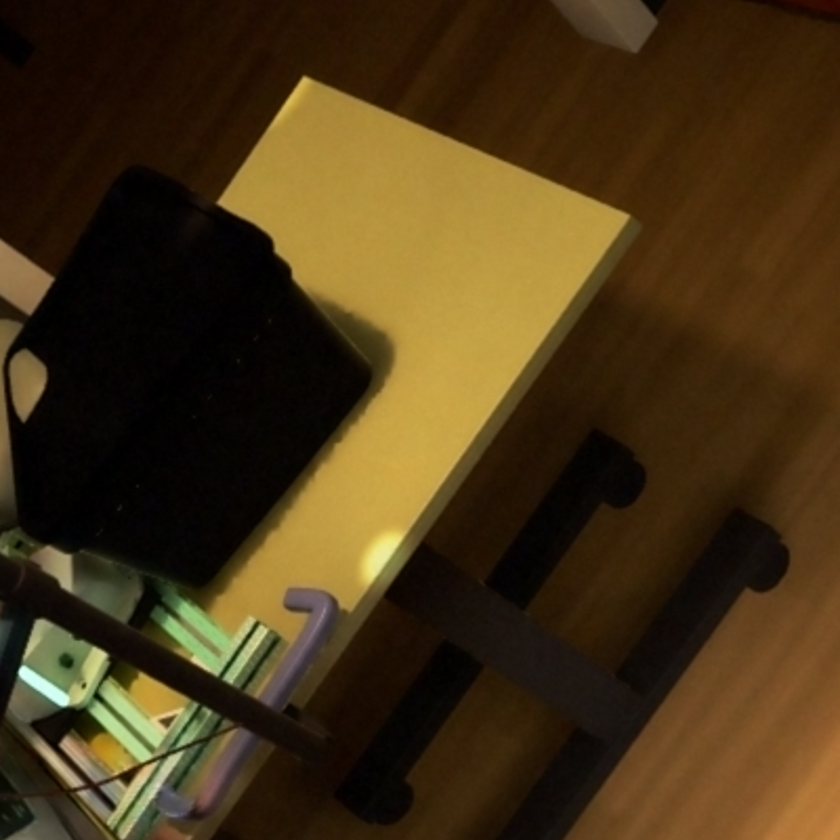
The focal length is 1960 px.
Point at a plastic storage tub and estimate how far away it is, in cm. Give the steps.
Location: (219, 425)
Edge pixels: (129, 569), (326, 315)
Apparent span = sqrt((326 - 129)^2 + (569 - 315)^2) = 321 px
Real span: about 34.3 cm
Distance = focal length * real span / apparent span = 1960 * 34.3 / 321 = 209.4 cm
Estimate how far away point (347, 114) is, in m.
2.354
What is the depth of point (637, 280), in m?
3.063
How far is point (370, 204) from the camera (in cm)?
226.2
